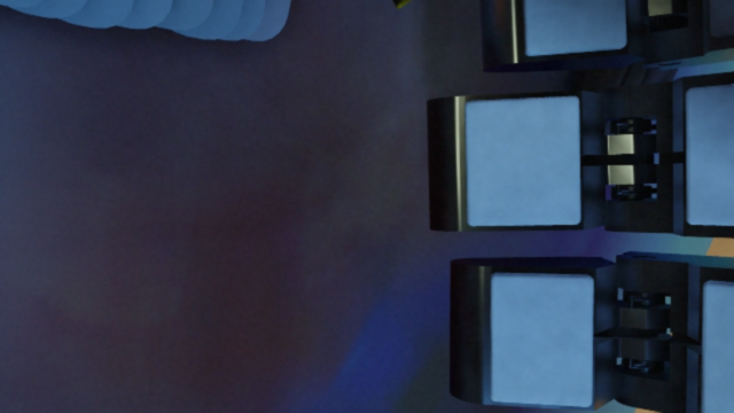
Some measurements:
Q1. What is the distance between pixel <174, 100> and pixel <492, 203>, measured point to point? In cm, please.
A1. around 8.6 centimeters

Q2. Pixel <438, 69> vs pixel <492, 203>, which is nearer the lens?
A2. pixel <492, 203>

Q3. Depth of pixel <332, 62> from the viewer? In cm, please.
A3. around 18.6 centimeters

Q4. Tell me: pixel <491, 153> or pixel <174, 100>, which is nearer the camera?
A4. pixel <491, 153>

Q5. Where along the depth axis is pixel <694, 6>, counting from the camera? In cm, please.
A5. around 13.8 centimeters

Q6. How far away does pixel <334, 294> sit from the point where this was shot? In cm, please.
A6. around 21.9 centimeters

